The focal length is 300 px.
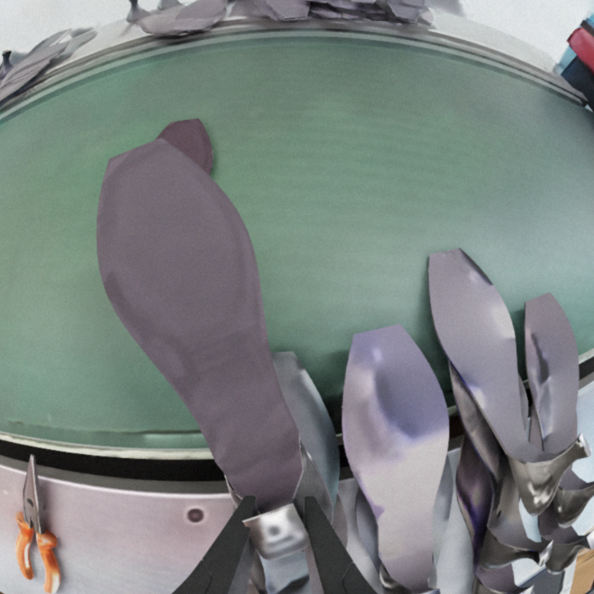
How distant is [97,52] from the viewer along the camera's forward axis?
31.0 centimetres

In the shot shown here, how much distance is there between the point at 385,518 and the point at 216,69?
0.506 m

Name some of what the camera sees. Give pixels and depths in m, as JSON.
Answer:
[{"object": "orange handled pliers", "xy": [29, 513], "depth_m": 0.136}, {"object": "grey paddle-shaped slab", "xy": [231, 391], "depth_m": 0.135}]

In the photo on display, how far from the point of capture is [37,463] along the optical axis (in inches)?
6.94

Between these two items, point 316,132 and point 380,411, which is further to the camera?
point 316,132

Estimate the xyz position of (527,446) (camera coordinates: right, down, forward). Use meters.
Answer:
(0.174, 0.113, 0.162)

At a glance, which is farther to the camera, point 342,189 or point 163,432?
point 342,189

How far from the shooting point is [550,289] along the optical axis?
0.250m

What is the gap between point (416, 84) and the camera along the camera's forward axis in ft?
1.057

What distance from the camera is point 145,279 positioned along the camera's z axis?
0.440 ft

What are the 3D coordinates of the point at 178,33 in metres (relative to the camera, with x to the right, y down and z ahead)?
(-0.172, -0.390, 0.300)

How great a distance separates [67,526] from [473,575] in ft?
1.177

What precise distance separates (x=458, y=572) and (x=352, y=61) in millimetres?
595

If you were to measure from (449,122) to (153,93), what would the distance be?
1.247 ft

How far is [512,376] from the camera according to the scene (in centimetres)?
19.4

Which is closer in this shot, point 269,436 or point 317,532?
point 317,532

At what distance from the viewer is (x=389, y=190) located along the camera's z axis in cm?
26.6

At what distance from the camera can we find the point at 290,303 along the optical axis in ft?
0.763
